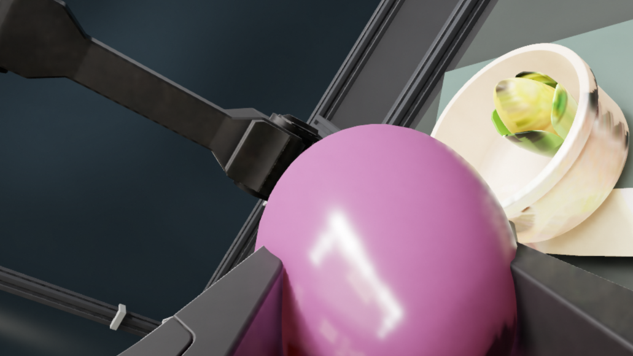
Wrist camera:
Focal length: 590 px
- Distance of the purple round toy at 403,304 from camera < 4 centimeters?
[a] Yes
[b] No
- b
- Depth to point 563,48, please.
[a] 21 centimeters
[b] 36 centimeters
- b
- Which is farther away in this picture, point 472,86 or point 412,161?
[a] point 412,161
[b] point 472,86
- b
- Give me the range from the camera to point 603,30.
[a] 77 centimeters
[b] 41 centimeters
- b
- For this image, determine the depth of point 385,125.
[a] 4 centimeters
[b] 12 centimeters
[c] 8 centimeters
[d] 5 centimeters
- b
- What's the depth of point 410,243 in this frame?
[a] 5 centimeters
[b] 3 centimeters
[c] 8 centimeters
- c
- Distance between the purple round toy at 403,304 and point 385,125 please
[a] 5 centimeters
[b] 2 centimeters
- a
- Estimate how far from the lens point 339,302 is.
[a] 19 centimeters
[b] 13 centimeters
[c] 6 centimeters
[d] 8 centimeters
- d
